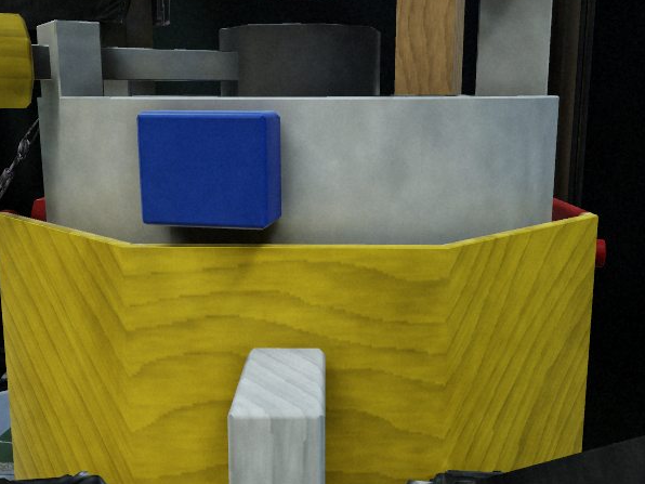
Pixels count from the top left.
[INFO] measured depth of the point at [44, 408] (cm): 14.1
[INFO] the point at [510, 318] camera depth (cm): 12.7
[INFO] the point at [332, 325] z-depth (cm): 11.4
[INFO] measured depth of the point at [101, 358] (cm): 12.2
[INFO] lens-to-point at [415, 233] distance (cm): 11.9
[INFO] range to the point at [324, 244] (cm): 11.7
[INFO] measured depth of the point at [311, 362] (cm): 10.9
